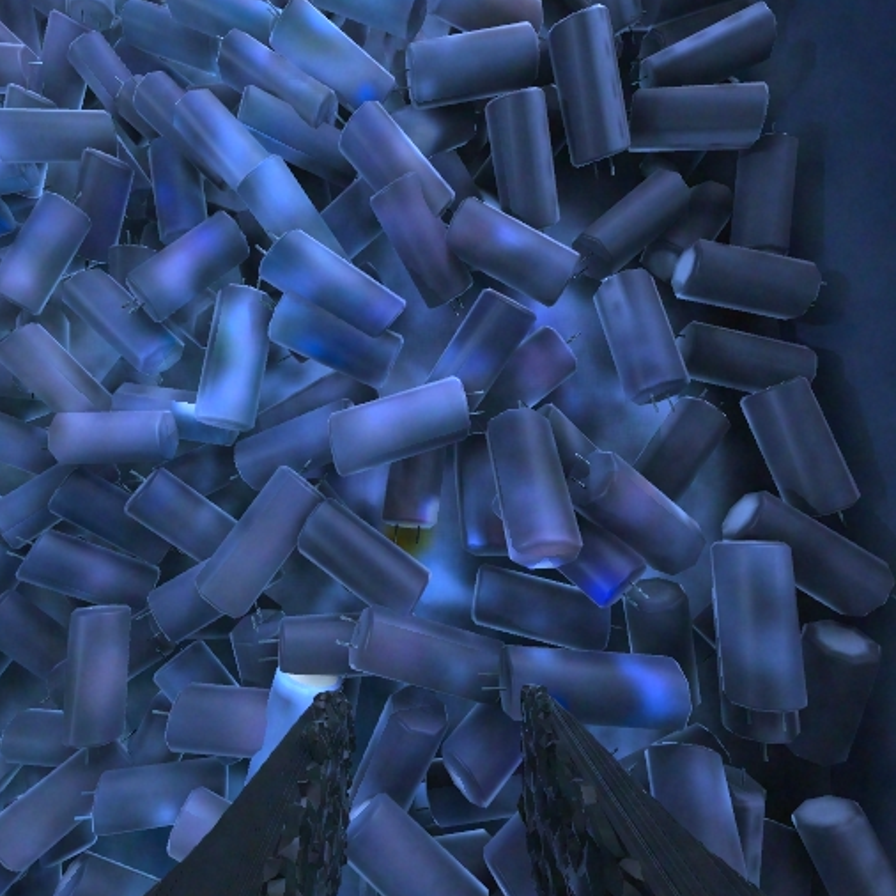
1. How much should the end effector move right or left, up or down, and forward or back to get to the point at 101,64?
89mm to the left, then 113mm up, then 120mm forward
